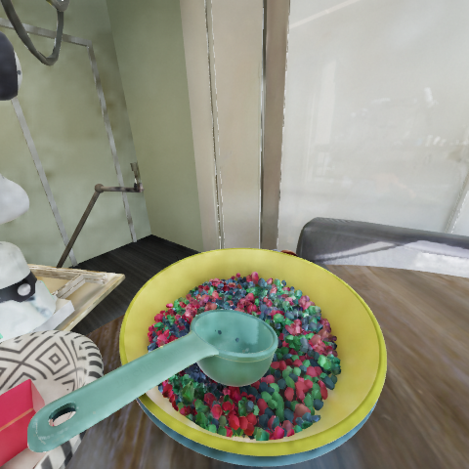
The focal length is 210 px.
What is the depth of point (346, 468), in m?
0.129
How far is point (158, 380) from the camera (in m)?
0.106
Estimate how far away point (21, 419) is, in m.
0.141
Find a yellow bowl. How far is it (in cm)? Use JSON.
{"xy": [367, 370], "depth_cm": 11.5}
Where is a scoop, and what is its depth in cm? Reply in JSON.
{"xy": [216, 357], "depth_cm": 12.9}
